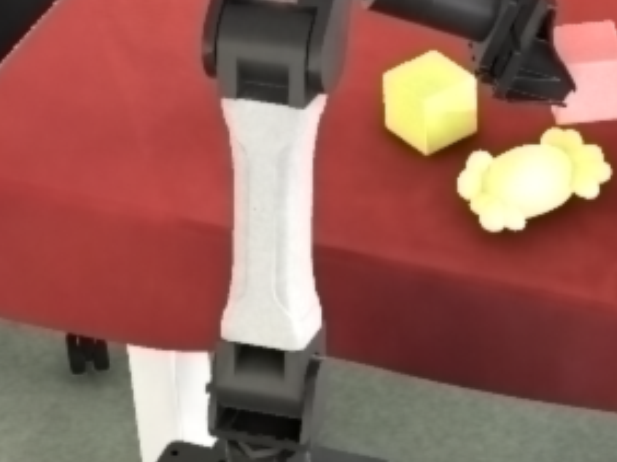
Can you tell how far the pale yellow block @ (412, 99) is from the camera? (in metres) Number only. 2.49
Please estimate how far the surface at (530, 259) lies from the surface at (5, 443). (in metres) Number only. 1.18
is the surface at (541, 226) closer than 2 m to the camera no
Please estimate how far the pink block @ (596, 40) lies from the pale yellow block @ (412, 99). (in metres) Number only. 0.21
